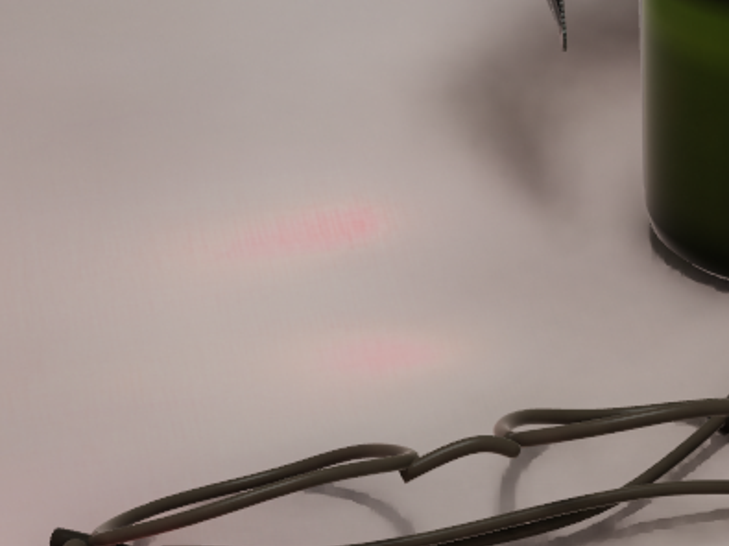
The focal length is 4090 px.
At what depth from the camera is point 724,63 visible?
2.526 ft

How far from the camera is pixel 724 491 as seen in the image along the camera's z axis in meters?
0.729

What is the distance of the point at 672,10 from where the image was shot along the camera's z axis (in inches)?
30.46

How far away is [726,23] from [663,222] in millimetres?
53

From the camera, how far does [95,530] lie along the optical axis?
0.710m

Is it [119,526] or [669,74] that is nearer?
[119,526]

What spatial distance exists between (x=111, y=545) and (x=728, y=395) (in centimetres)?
12.5

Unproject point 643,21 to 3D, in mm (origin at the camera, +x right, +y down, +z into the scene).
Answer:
(54, -49, 789)

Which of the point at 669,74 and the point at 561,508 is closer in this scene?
the point at 561,508

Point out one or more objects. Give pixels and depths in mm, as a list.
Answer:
- eyeglasses (569, 511): 723 mm

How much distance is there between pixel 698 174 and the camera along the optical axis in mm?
787

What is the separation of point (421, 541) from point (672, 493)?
0.153 ft

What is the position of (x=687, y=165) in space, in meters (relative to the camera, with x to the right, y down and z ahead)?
(0.062, -0.021, 0.788)

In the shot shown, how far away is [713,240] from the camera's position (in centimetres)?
79.2

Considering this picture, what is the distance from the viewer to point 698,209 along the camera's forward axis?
0.791m

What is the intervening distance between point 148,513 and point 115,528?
1.3 centimetres

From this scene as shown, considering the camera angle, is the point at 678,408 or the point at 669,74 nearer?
the point at 678,408

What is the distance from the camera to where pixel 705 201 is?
789 millimetres
